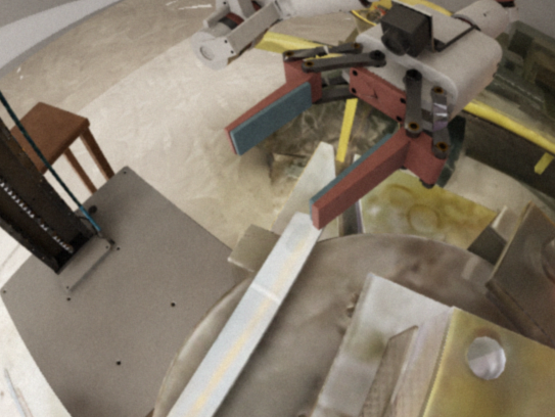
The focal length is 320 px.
(1) I need to know which of the grey metal strip seen at (x=188, y=410) and the point at (x=185, y=271) is farther from the camera.
Solution: the point at (x=185, y=271)
(2) depth from camera for the point at (x=30, y=121)
In millimetres, please.
Solution: approx. 806 mm
(3) Can you tell how far the point at (x=495, y=51) is from the camera? In millimetres, please.
Solution: approx. 178 mm
(4) how far apart the point at (x=134, y=286) and the grey metal strip seen at (x=188, y=410)
In millimetres, please.
Solution: approx. 633 mm
(5) How far away from the viewer does the point at (x=498, y=79) sit? In millimetres, please.
Solution: approx. 737 mm
